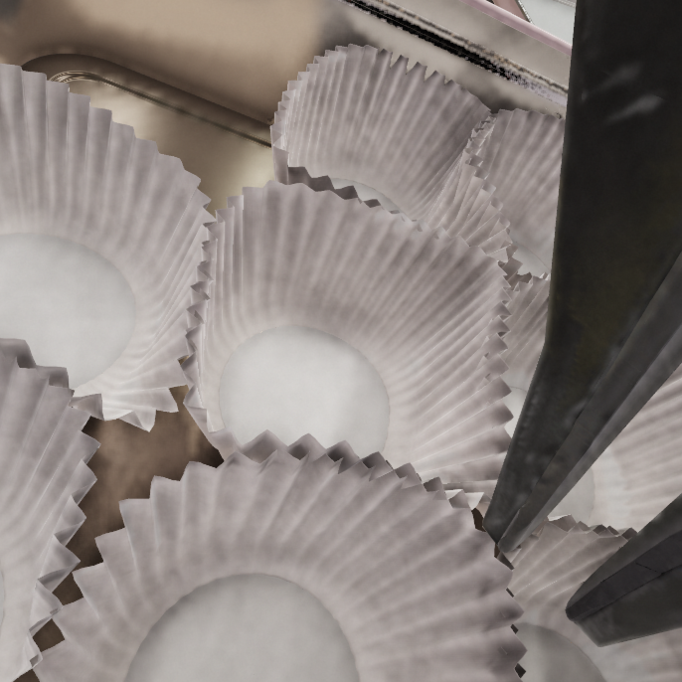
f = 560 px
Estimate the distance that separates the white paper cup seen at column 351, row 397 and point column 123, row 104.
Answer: 10.4 cm
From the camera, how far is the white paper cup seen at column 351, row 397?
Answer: 12.9 cm, roughly.
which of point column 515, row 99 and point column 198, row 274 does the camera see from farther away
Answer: Point column 515, row 99 is further.
